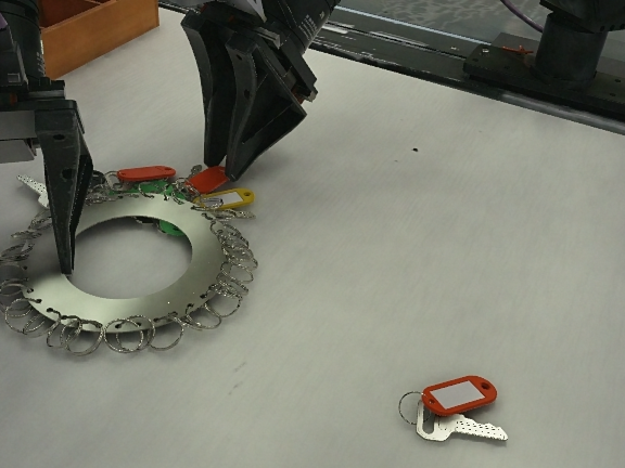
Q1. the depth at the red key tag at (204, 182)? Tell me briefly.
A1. Looks like 0.543 m.

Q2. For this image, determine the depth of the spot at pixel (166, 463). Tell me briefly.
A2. Roughly 0.350 m.

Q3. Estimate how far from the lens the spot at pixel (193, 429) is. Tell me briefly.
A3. Roughly 0.367 m.

